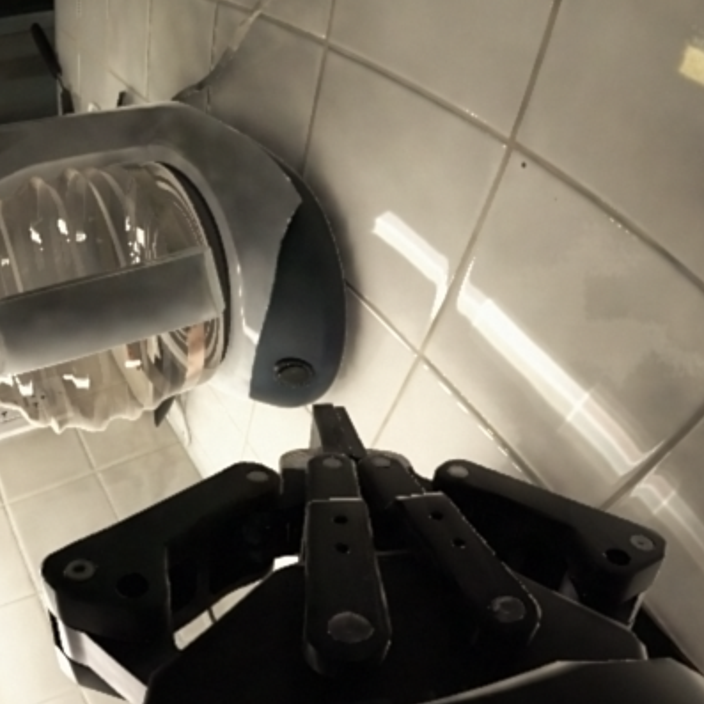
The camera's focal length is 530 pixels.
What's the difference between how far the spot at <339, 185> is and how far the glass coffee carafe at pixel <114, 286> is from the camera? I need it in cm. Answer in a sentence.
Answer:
The range offset of the spot at <339, 185> beyond the glass coffee carafe at pixel <114, 286> is 8.7 centimetres.
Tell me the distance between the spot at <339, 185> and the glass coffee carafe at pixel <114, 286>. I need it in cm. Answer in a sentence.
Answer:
The actual distance between the spot at <339, 185> and the glass coffee carafe at pixel <114, 286> is close to 13.3 centimetres.
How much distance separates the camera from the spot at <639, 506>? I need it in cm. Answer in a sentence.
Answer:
The spot at <639, 506> sits 18.6 centimetres from the camera.
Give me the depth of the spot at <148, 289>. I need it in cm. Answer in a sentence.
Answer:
The camera sees the spot at <148, 289> at a depth of 18.0 centimetres.
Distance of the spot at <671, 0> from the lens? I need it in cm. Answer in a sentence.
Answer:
By my estimate, the spot at <671, 0> is 11.8 centimetres from the camera.
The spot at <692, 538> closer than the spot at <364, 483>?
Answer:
No.
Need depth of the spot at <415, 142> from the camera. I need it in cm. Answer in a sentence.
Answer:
Along the camera's viewing axis, the spot at <415, 142> is 21.6 centimetres out.
